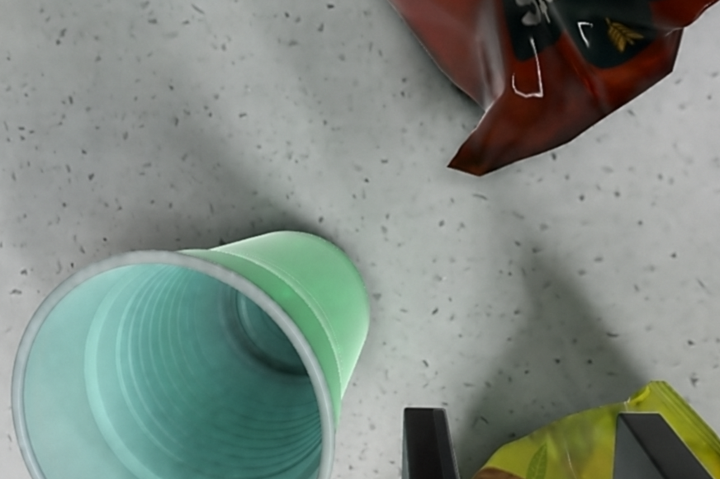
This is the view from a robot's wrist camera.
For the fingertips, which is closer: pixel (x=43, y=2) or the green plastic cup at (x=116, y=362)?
the green plastic cup
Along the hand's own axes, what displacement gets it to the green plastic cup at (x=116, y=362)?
105 mm left, 32 mm down, 135 mm forward
